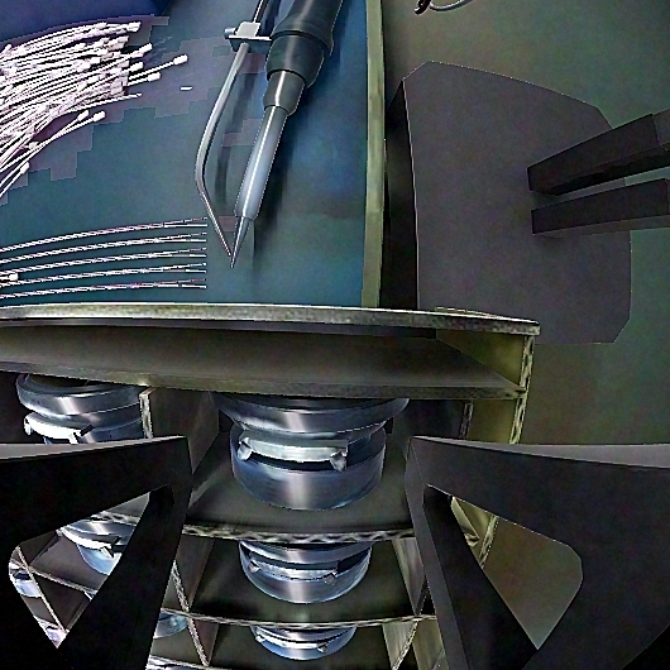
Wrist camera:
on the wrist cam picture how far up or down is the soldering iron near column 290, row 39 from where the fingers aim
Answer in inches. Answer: 5.3 inches up.
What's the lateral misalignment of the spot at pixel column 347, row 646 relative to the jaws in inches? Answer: 0.8 inches right.
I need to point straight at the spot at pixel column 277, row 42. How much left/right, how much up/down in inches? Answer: 0.3 inches left, then 5.4 inches up.
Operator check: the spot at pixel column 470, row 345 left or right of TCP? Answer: Right.
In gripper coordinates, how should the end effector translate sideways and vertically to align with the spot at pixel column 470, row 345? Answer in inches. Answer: 2.1 inches right, then 1.0 inches up.
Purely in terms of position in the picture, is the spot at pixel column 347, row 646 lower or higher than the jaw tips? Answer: Lower.
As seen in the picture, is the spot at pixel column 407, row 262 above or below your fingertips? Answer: Above.
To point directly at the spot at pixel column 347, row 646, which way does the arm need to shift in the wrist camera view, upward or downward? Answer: Down.
